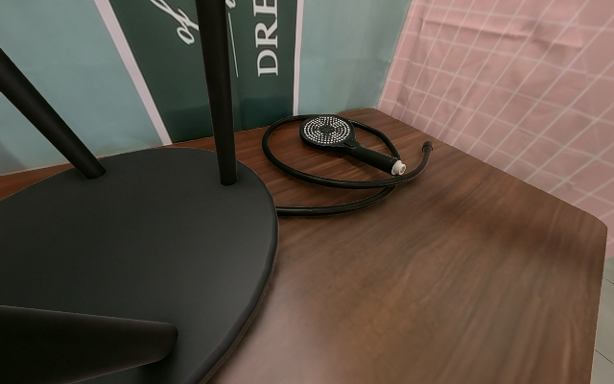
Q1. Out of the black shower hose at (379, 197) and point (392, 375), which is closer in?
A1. Point (392, 375) is closest.

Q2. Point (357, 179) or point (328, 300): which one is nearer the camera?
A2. It's point (328, 300).

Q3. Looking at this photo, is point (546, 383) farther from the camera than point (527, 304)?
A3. No.

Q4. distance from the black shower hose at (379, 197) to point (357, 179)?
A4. Estimated: 67mm.

